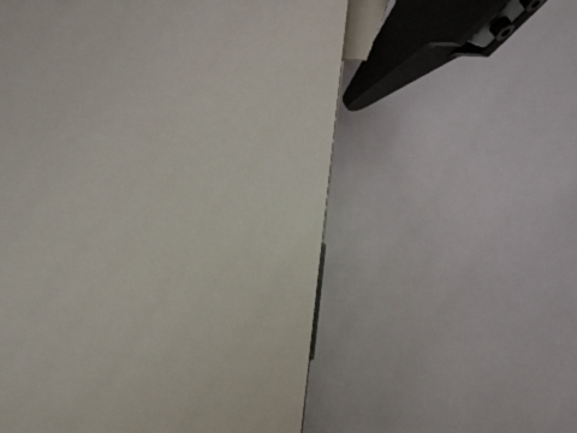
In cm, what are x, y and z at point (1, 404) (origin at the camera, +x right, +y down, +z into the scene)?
(-6.2, 4.1, 36.4)

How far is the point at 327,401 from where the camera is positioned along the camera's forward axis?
1.454 feet

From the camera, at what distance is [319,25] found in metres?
0.399

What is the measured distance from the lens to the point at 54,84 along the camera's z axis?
1.281ft

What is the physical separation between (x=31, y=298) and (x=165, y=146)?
4.7 cm

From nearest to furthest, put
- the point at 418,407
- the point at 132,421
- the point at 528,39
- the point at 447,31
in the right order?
the point at 132,421, the point at 447,31, the point at 418,407, the point at 528,39

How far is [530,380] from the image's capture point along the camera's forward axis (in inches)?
17.53

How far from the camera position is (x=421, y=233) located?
45.8cm

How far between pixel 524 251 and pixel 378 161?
48mm

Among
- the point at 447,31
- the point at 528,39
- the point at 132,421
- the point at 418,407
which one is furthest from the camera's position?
the point at 528,39

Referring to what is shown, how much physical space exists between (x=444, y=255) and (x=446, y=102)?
45 millimetres

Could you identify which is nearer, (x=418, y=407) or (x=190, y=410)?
(x=190, y=410)

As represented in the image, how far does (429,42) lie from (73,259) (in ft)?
0.330

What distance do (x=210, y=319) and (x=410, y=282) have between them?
0.094 meters

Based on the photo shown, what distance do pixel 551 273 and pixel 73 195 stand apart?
0.468 ft

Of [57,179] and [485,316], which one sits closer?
[57,179]

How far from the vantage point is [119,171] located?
15.12 inches

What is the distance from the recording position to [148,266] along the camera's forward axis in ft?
1.237

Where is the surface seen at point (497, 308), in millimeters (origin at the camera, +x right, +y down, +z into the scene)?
(56, 25, 451)

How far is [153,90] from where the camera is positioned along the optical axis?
0.391 metres

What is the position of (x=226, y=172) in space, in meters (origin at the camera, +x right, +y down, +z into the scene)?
(-0.014, -0.010, 0.386)

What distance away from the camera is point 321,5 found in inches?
15.80

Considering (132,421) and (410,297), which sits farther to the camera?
(410,297)
